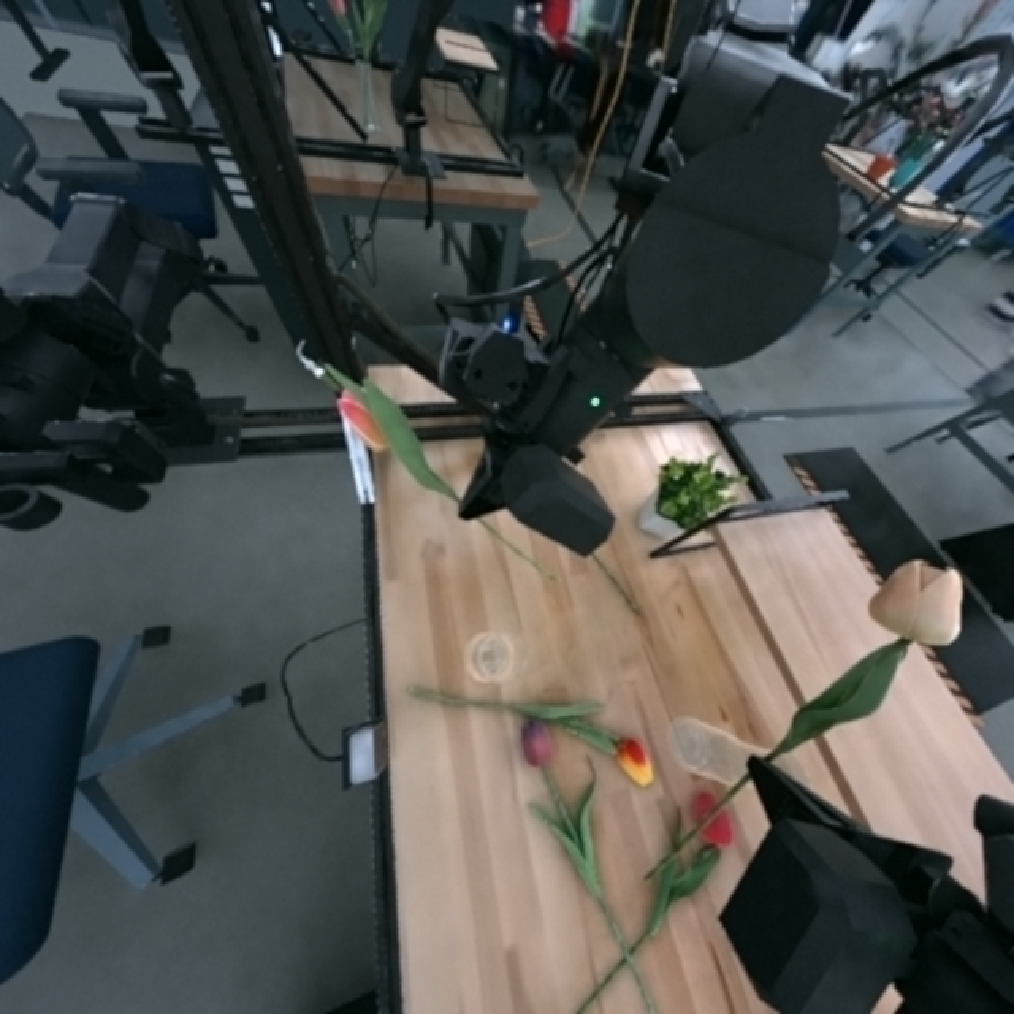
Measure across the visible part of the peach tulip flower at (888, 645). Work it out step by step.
Real size ~ 13.1 cm
Edges: (806, 741), (954, 570)
Apparent size = sqrt((954 - 806)**2 + (741 - 570)**2) = 226 px
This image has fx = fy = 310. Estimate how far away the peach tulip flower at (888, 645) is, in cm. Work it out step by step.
Distance = focal length * real size / apparent size = 310 * 13.1 / 226 = 18.0 cm
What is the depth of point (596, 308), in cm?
16.9
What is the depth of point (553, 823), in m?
0.346
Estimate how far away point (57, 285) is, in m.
0.291
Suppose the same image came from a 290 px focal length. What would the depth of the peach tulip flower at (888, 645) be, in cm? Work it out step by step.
Distance = focal length * real size / apparent size = 290 * 13.1 / 226 = 16.8 cm
